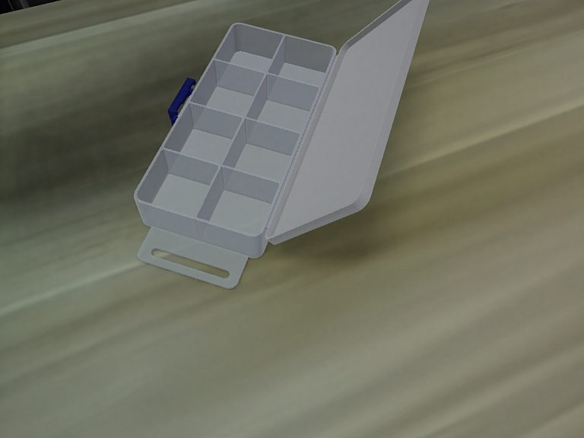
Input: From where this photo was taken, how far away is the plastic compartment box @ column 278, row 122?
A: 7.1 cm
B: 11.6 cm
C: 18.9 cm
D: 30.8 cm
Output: D
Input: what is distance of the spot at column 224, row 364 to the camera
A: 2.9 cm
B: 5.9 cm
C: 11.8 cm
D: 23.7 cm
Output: D
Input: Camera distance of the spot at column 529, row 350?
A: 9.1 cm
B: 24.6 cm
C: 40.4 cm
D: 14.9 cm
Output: B
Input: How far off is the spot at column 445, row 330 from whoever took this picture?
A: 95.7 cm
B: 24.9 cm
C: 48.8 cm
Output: B
